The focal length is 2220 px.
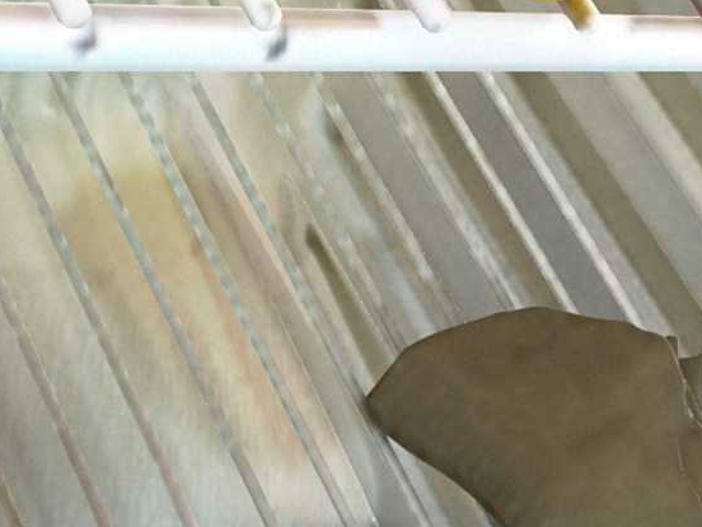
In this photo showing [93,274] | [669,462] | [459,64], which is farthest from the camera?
[93,274]

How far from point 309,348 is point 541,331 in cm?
24.2

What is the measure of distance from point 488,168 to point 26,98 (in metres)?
0.22

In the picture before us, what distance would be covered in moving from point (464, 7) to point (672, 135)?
10.5 centimetres

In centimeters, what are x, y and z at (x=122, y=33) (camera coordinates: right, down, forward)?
(-2.2, -2.2, 21.2)

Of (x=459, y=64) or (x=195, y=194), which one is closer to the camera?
(x=459, y=64)

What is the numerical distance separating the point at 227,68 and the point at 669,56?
0.06 meters

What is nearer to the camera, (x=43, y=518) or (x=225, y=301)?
(x=43, y=518)

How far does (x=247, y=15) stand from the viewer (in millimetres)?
221

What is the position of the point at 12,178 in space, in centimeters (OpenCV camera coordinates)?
(-12.0, -3.0, 79.3)

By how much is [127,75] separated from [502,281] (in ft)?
0.54

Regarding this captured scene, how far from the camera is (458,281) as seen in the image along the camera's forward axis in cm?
73.6

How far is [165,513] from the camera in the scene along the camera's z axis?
29.06 inches

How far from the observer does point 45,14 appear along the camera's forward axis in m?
0.21

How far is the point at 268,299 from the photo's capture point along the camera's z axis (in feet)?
2.68

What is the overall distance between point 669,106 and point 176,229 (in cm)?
22.2

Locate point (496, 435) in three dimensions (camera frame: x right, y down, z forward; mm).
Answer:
(36, 42, 545)

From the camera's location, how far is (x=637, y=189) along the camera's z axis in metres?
0.67

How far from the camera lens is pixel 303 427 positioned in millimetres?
559

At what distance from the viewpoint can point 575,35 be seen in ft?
0.81

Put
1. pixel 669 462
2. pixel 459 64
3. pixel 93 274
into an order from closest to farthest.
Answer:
1. pixel 459 64
2. pixel 669 462
3. pixel 93 274

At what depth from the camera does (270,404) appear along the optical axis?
78.8 cm

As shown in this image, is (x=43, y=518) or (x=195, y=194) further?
(x=195, y=194)
